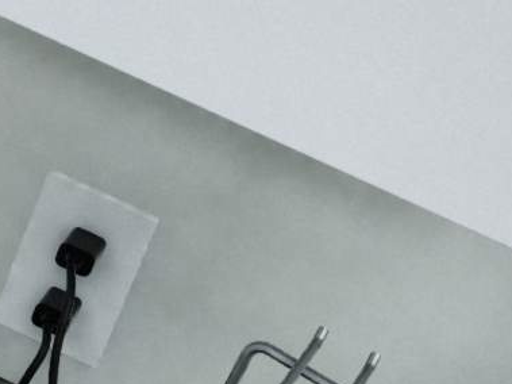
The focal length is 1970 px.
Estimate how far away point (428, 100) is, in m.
0.826
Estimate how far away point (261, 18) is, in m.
0.833
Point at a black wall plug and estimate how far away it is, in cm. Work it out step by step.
Position in the image: (76, 252)
Edge pixels: (62, 242), (98, 260)
Span in the image = √((98 - 62)² + (260 - 242)²) = 40 px
Physical span ≈ 2.5 cm
Distance = focal length · physical span / span in the image = 1970 · 2.5 / 40 = 123.1 cm
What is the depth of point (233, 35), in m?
0.839
